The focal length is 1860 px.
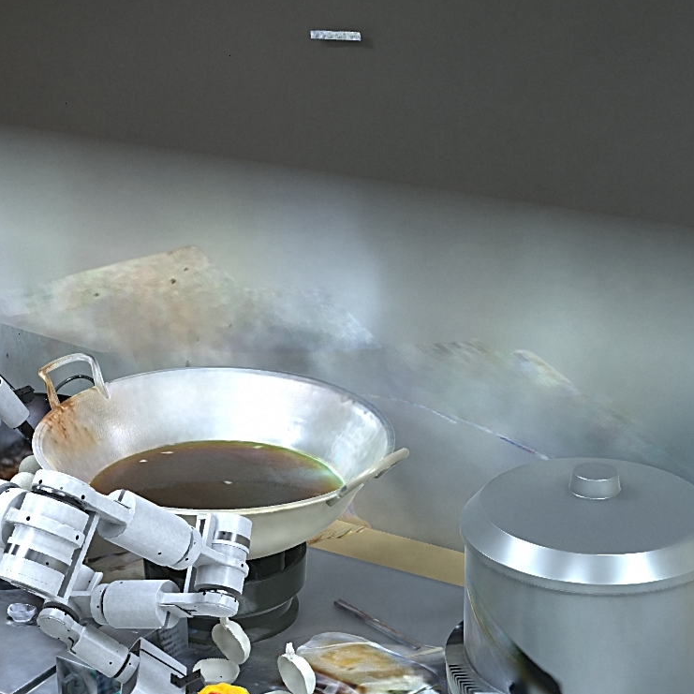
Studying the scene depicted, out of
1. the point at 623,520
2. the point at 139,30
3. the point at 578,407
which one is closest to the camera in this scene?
the point at 623,520

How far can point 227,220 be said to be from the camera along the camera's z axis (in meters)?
3.624

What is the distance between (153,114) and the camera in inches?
143.41

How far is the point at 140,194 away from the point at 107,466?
650mm

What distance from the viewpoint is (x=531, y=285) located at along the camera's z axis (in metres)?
3.306

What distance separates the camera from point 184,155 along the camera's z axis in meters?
3.631

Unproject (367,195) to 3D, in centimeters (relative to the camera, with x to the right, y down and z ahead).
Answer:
(3.8, -28.1, 343.3)

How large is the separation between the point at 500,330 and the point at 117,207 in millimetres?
879

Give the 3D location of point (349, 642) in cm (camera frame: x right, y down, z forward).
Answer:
(0.5, 49.5, 311.9)

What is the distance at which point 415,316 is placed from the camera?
11.343 feet

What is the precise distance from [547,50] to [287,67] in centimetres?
53.6

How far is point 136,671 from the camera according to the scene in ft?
9.151

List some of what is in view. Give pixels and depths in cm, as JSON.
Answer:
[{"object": "white rounded container", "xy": [305, 682], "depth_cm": 295.3}, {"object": "grey rice cooker", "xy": [608, 563], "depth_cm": 274.3}]

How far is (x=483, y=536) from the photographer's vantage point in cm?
284.9

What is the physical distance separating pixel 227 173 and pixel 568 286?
0.736 metres

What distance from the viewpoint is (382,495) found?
3.624 meters

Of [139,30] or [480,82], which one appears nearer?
[480,82]

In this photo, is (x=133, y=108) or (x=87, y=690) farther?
(x=133, y=108)
